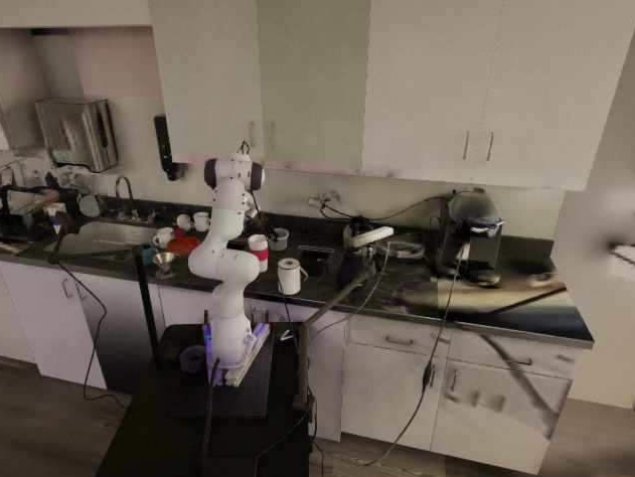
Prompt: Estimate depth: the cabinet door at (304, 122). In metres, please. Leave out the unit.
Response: 1.67

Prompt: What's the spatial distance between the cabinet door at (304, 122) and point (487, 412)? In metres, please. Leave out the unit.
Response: 1.43

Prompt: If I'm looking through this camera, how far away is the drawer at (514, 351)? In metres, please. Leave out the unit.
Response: 1.60

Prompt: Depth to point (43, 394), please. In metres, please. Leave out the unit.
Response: 2.30

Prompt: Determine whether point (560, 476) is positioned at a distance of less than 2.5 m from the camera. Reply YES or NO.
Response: YES

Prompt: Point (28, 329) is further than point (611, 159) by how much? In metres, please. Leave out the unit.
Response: 0.47

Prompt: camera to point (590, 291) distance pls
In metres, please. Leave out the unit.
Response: 2.06

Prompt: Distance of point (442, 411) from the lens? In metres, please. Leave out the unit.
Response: 1.81

